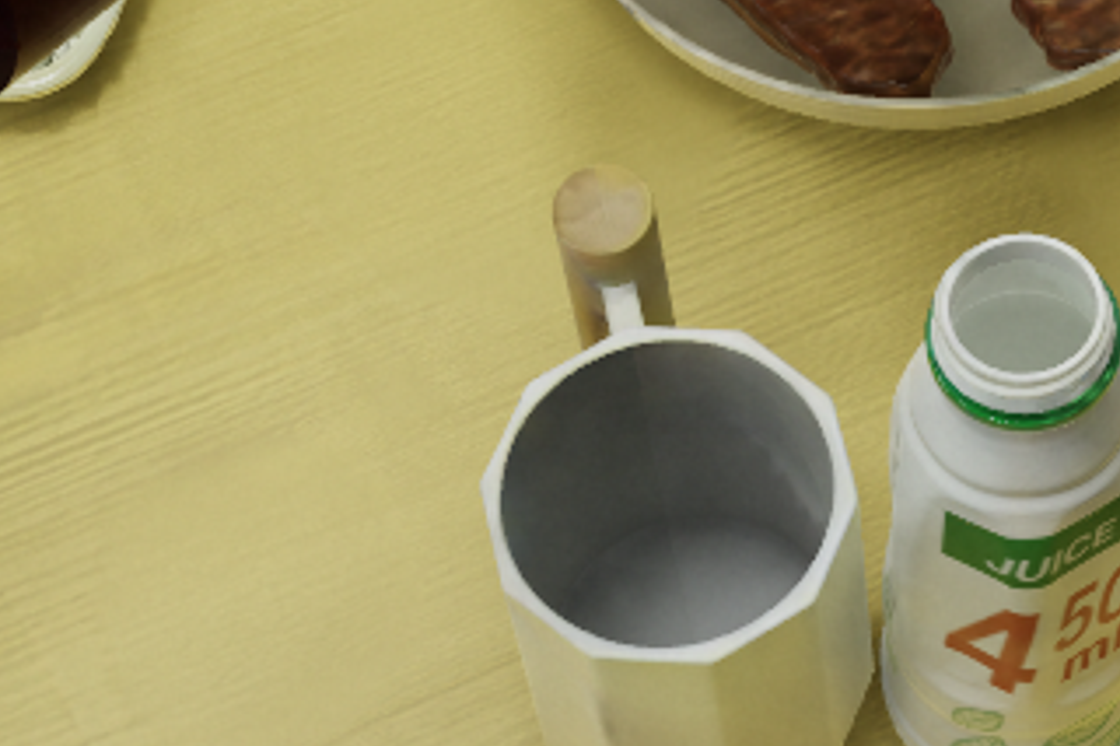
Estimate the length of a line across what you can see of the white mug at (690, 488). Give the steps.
Physical span ≈ 8.0 cm
Edge pixels: (490, 533), (846, 454)
Span in the image = √((846 - 490)² + (533 - 454)²) = 365 px
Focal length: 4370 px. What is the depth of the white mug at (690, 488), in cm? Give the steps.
Distance = focal length · physical span / span in the image = 4370 · 8.0 / 365 = 95.8 cm
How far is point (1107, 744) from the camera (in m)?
1.02
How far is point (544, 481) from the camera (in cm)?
100.5
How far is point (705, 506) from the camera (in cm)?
106.1
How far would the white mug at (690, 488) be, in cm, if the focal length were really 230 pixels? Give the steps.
Distance = focal length · physical span / span in the image = 230 · 8.0 / 365 = 5.0 cm
